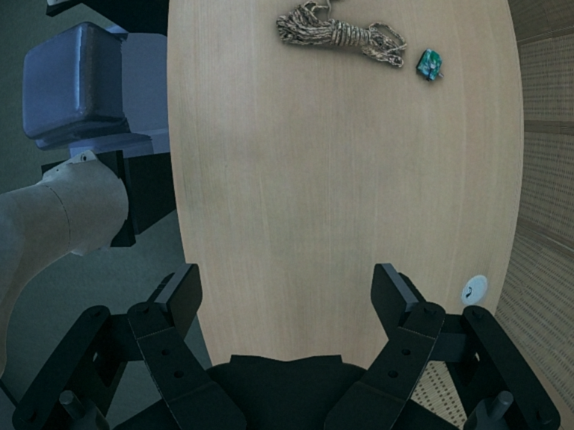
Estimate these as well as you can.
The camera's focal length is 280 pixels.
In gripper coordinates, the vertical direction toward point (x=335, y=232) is down.
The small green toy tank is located 42.4 centimetres from the end effector's fingertips.
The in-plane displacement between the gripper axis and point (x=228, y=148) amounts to 9.1 centimetres to the left and 5.0 centimetres up.
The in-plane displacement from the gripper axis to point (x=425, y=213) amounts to 24.8 centimetres to the right and 5.8 centimetres down.
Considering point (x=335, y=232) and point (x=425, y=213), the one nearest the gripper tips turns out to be point (x=335, y=232).
